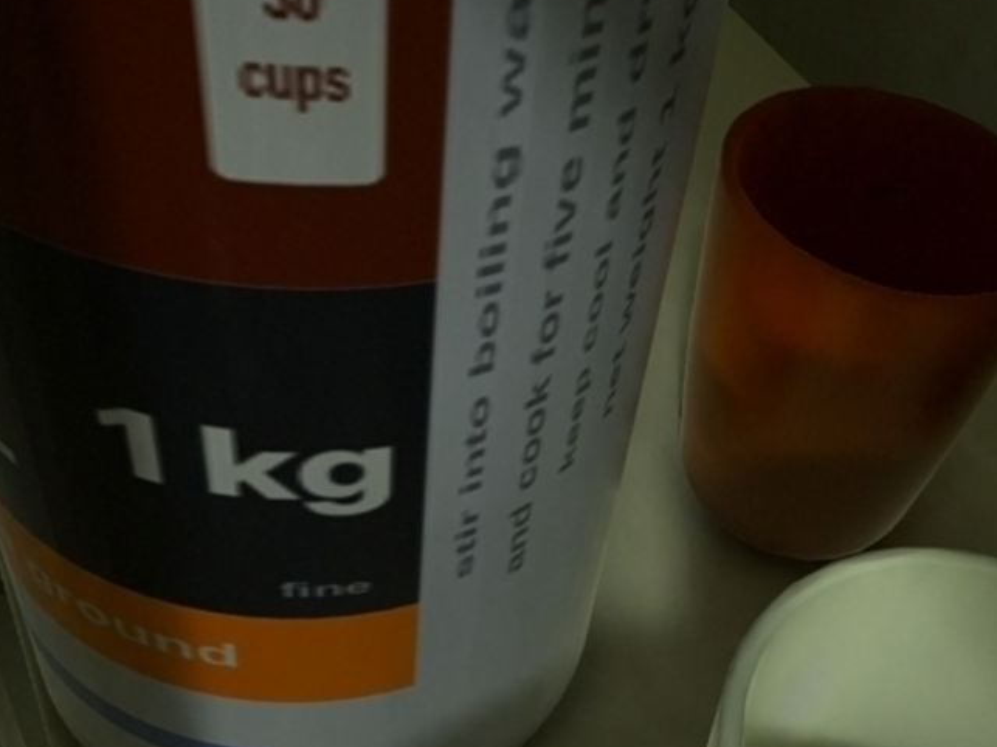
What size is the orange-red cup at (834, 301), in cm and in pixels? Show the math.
True size ≈ 11.8 cm
Edges: (711, 517), (946, 107)
Size in the image = √((946 - 711)² + (517 - 107)²) = 473 px
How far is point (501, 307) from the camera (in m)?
0.173
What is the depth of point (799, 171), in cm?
32.2
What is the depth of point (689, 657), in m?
0.307
